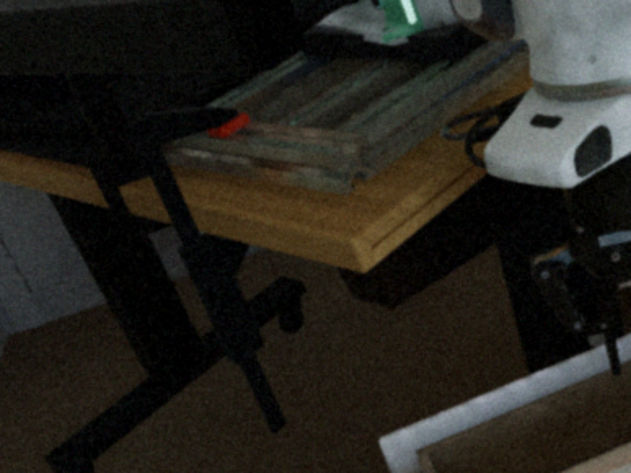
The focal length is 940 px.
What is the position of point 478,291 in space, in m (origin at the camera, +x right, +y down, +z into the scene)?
(0.366, 0.122, 2.072)

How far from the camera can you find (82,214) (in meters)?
1.77

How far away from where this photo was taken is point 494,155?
21.65 inches

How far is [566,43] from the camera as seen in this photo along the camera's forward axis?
52.9cm

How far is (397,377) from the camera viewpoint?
189.3 cm

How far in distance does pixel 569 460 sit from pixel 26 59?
60.2 cm

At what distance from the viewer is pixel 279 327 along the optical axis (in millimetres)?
2207

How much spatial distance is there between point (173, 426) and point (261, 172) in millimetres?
1267

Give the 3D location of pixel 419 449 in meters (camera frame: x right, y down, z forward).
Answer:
(0.088, 0.180, 0.777)

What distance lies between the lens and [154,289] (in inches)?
74.55

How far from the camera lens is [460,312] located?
6.635 feet

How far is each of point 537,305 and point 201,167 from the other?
373 mm

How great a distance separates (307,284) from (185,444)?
563 mm

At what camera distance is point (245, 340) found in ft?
3.00

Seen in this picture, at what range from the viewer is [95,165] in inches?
37.17

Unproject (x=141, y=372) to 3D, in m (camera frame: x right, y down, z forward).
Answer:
(-0.394, 0.317, 2.226)
